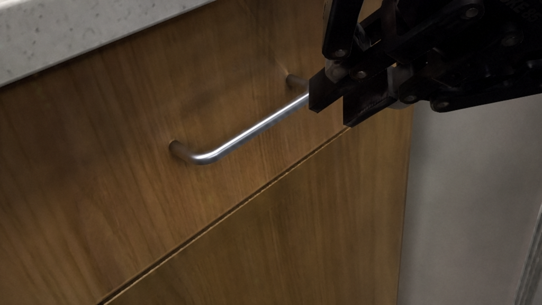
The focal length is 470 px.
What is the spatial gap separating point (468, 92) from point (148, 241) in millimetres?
208

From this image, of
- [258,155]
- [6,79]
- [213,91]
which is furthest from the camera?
[258,155]

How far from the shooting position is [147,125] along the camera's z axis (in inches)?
10.59

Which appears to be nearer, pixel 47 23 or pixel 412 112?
pixel 47 23

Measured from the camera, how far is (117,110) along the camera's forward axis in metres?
0.252

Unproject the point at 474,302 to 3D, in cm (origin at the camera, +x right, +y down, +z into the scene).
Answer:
(29.5, 21.7, 68.5)

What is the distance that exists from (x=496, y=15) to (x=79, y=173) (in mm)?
213

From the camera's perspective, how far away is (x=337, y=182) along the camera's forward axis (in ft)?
1.449

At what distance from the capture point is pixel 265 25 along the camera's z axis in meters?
0.304

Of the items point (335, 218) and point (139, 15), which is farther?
point (335, 218)

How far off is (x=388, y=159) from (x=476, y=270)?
10.59 inches

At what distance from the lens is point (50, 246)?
0.254 m

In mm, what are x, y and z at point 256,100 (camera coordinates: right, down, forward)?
(-10, -36, 324)

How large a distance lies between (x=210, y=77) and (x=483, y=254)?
1.642 feet

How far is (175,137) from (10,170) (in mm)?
92

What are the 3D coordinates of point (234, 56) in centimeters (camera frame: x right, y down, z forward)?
(-2.3, -6.0, 29.5)

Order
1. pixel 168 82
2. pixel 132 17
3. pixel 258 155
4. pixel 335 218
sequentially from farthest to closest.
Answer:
1. pixel 335 218
2. pixel 258 155
3. pixel 168 82
4. pixel 132 17

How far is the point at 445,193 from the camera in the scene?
62.2cm

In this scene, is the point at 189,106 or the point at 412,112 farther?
the point at 412,112

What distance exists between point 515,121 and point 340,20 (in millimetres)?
384

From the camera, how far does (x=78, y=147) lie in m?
0.244

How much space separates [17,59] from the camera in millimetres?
190

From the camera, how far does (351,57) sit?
225 millimetres
